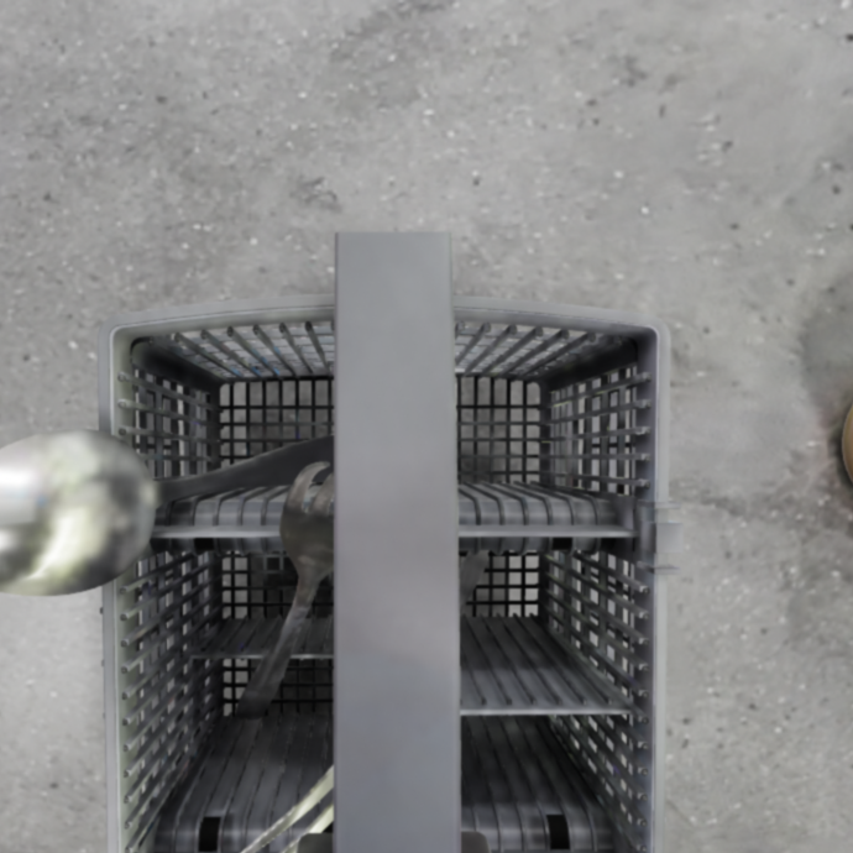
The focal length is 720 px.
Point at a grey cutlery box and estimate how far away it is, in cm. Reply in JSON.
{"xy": [508, 707], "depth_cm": 20.1}
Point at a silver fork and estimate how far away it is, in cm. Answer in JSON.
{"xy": [303, 547], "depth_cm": 19.6}
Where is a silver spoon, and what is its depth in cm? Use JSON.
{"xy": [16, 518], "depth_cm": 15.7}
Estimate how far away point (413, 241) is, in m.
0.100
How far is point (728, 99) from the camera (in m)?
0.330
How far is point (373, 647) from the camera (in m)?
0.093
